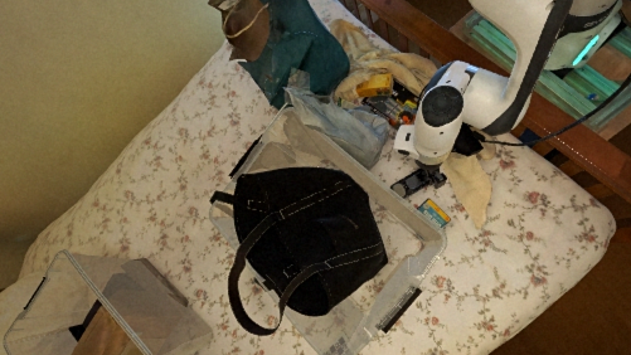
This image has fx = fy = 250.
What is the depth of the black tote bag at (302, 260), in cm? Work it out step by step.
True size ≈ 37.7 cm
Opposite edges: (273, 170), (320, 315)
Size in the image = √((320 − 273)² + (315 − 170)²) = 152 px
Depth = focal length × true size ÷ size in the image = 250 × 37.7 ÷ 152 = 62.0 cm
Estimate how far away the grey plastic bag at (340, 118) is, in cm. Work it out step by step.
True size ≈ 30.9 cm
Opposite edges: (288, 81), (382, 148)
Size in the image = √((382 − 288)² + (148 − 81)²) = 115 px
Depth = focal length × true size ÷ size in the image = 250 × 30.9 ÷ 115 = 67.2 cm
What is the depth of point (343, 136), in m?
0.654
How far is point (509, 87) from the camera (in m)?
0.402
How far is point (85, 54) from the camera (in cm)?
104.2
